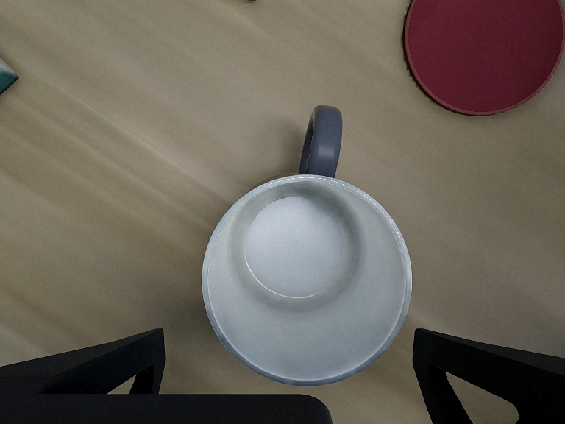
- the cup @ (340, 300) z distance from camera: 239 mm
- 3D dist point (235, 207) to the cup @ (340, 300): 105 mm
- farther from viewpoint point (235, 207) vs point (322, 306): Point (322, 306)
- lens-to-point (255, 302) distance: 239 mm
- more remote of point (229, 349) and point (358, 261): Point (358, 261)
